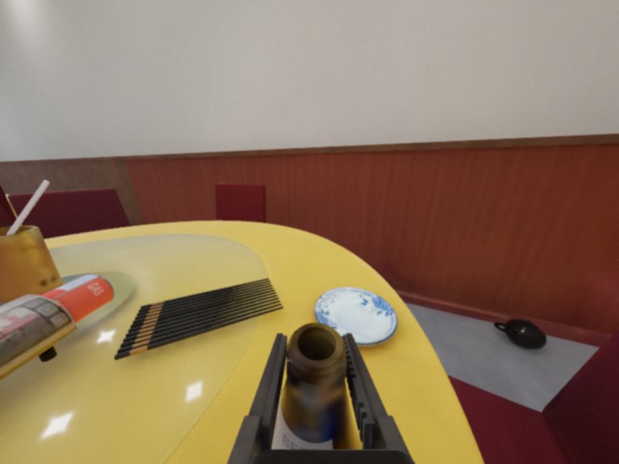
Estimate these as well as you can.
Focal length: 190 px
<question>Is the spot at (218, 305) in front of the chopstick near (169, 328), as seen from the camera?</question>
<answer>No</answer>
<question>Give me the range from the camera to the portable gas stove near (32, 316). Report lengths in mm.</question>
<answer>268 millimeters</answer>
<question>How far does the camera sit from the spot at (219, 196) in mm?</question>
<answer>1521 millimeters</answer>
<question>Depth to the spot at (598, 453), please. Report lengths in mm.</question>
<answer>365 millimeters</answer>
<question>Say how far the spot at (282, 425) is from the chopstick near (169, 328). Report lengths in mm.</question>
<answer>355 millimeters</answer>
